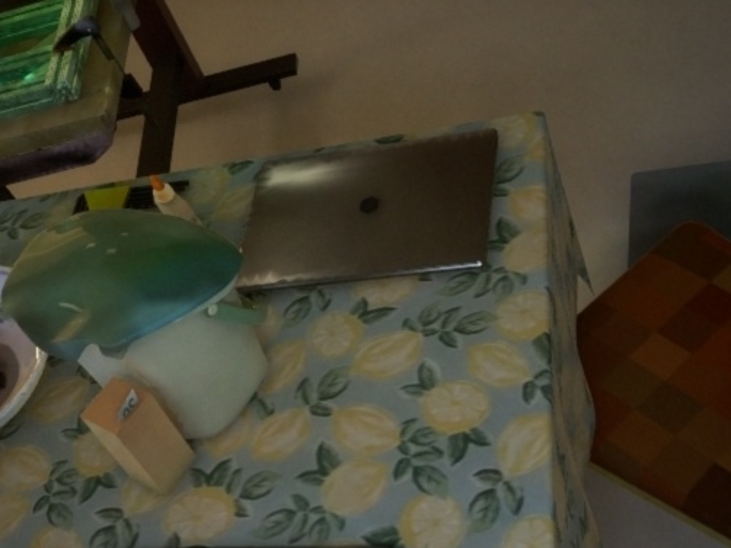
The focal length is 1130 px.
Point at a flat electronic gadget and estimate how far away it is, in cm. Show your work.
Pixel: (283, 247)
Opposite edges: (244, 225), (493, 197)
Span in pixels = sqrt((493 - 244)^2 + (225 - 197)^2) = 251 px
True span ≈ 35.0 cm
Depth = focal length * true span / span in pixels = 1130 * 35.0 / 251 = 157.6 cm
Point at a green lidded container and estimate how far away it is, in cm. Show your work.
Pixel: (124, 282)
Opposite edges: (37, 235), (264, 374)
Span in pixels = sqrt((264 - 37)^2 + (374 - 235)^2) = 266 px
True span ≈ 31.5 cm
Depth = focal length * true span / span in pixels = 1130 * 31.5 / 266 = 133.8 cm
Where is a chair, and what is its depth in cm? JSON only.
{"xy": [727, 445], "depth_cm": 153.2}
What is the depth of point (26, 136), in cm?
174.8
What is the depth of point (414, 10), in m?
3.043
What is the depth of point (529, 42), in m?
2.836
